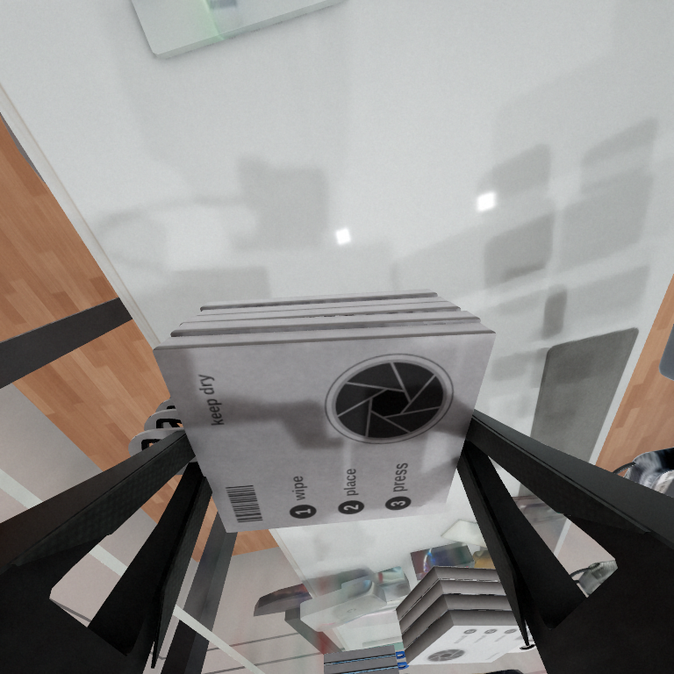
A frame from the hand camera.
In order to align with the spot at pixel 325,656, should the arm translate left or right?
left
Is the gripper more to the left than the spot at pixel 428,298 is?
Yes.
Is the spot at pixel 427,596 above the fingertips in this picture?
No.
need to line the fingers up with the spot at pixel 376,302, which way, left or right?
right
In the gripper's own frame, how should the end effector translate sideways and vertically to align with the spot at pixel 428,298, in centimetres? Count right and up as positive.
(3.8, 4.7)
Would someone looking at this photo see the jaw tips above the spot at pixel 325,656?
Yes.
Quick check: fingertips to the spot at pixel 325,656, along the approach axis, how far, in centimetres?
2.2
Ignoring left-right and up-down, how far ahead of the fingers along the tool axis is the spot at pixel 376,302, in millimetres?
15
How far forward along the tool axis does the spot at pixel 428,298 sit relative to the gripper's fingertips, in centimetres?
1.6
